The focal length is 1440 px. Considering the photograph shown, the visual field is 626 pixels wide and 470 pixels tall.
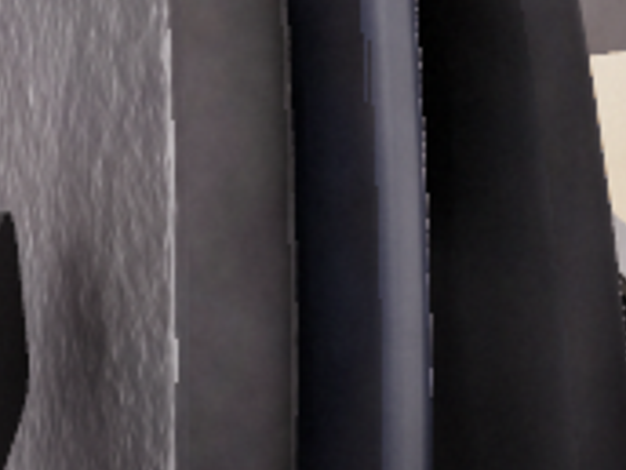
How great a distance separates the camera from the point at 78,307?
16.3cm

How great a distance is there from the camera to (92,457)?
0.161 metres

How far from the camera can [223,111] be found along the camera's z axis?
0.124 m

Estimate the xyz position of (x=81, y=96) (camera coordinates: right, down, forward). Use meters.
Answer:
(-0.026, -0.015, 0.159)

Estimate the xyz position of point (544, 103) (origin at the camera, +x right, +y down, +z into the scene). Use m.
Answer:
(0.019, -0.011, 0.121)

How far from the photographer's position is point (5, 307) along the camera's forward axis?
147 millimetres

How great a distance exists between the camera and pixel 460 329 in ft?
0.431

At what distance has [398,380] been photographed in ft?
0.398

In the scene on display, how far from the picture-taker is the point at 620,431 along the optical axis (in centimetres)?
12.4

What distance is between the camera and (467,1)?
12.4 cm

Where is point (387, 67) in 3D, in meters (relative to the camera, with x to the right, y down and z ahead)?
(0.006, -0.014, 0.119)

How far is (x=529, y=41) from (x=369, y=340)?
0.028 meters

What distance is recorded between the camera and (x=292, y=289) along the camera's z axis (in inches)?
5.02

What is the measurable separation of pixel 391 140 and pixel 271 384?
0.079 ft
